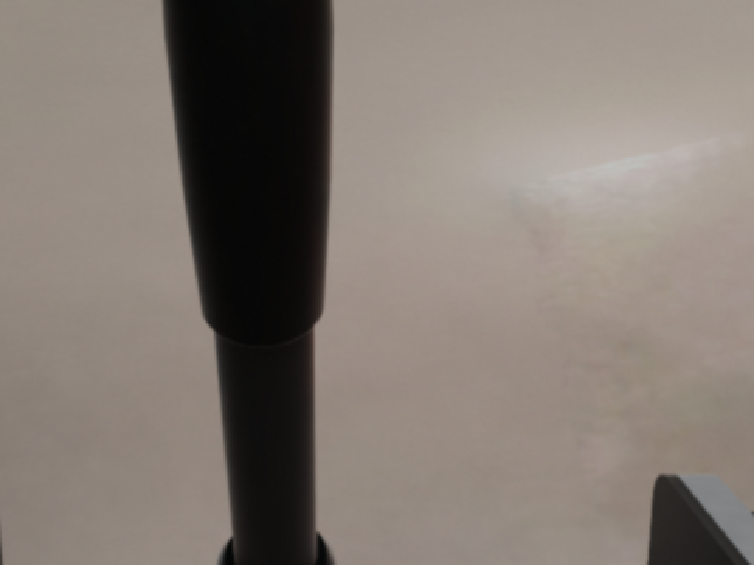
Question: Sideways adjustment for the surface at (250, 312)? Answer in m. Roughly is fine. Reply in plain English.
Answer: Roughly 0.02 m left.

Question: How much does the wrist need to advance for the fingertips to be even with the surface at (250, 312)? Answer in m. Roughly is fine. Reply in plain English.
Answer: Still 0.11 m.

Question: How far is the surface at (292, 204) from my fingertips? Answer in m. Roughly is fine. Reply in plain English.
Answer: Around 0.11 m, I'd say.

Question: How far must the fingertips go to be at the black phone stand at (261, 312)? Answer in m. Roughly is fine. Reply in plain English.
Answer: Estimated at 0.12 m.

